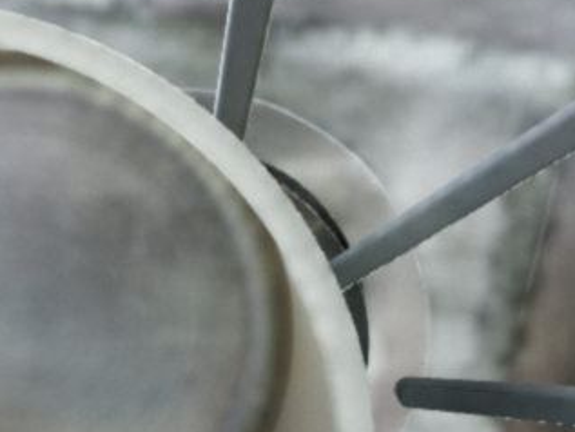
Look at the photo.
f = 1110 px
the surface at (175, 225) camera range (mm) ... 301
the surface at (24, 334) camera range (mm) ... 304
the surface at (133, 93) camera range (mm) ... 196
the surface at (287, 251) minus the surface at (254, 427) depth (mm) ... -106
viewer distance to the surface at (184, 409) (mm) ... 310
